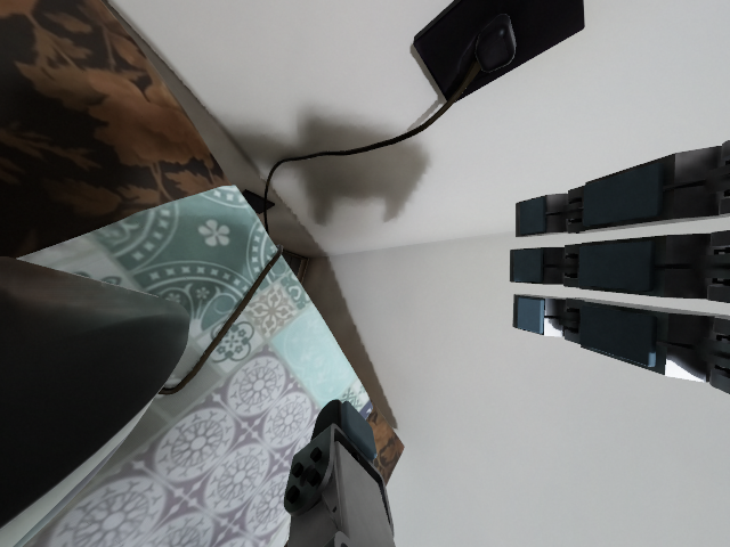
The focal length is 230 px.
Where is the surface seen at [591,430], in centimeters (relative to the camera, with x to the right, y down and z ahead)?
(38.3, 26.5, 38.5)

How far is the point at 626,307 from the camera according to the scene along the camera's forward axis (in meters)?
0.108

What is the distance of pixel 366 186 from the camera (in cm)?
49.4

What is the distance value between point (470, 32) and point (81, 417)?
0.360 meters

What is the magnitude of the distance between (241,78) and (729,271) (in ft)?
1.473

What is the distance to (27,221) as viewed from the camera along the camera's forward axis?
0.191m

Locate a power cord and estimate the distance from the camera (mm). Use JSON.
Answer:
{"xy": [495, 40], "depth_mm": 193}

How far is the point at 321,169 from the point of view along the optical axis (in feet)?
1.517

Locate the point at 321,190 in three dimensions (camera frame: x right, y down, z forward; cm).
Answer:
(-10.5, -19.8, 54.5)

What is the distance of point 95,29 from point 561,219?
1.459 feet

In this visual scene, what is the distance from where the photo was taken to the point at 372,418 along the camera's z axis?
1.548 ft

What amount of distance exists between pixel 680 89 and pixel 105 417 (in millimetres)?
503

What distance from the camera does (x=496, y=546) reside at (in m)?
0.419

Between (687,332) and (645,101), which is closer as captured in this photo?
(687,332)

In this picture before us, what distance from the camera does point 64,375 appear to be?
0.091 metres

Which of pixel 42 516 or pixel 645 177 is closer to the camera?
pixel 42 516

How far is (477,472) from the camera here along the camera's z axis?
18.56 inches

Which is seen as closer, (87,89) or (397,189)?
(87,89)
